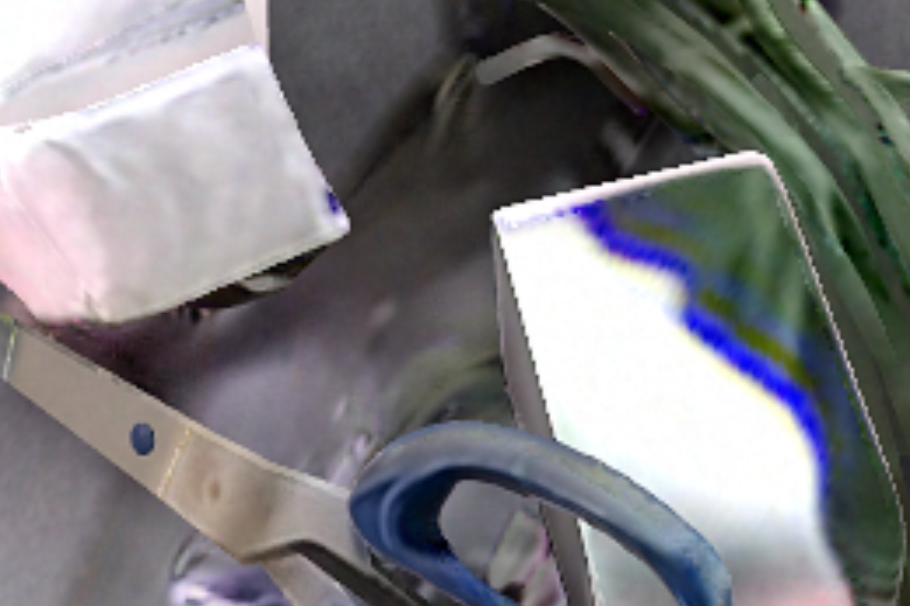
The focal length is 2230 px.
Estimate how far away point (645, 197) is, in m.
0.384
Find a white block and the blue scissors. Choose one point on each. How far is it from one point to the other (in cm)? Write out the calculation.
White block: at (106, 215), depth ≈ 38.3 cm
Blue scissors: at (281, 509), depth ≈ 38.2 cm
Difference in the image plane ≈ 5.9 cm
Depth difference = 38.3 − 38.2 = 0.1 cm
Total distance = √(difference in the image plane² + depth difference²) = √(5.9² + 0.1²) = 5.9 cm
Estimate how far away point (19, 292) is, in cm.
41.1
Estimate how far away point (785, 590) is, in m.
0.352
